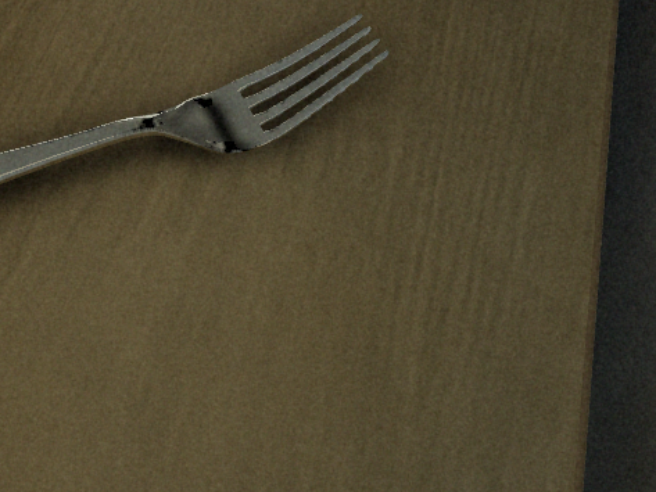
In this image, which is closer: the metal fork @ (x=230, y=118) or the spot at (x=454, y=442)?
the spot at (x=454, y=442)
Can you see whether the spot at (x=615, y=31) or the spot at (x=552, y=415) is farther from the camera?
the spot at (x=615, y=31)
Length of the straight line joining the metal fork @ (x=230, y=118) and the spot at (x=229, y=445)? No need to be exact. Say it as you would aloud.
ten centimetres
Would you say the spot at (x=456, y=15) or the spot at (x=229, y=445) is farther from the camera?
the spot at (x=456, y=15)
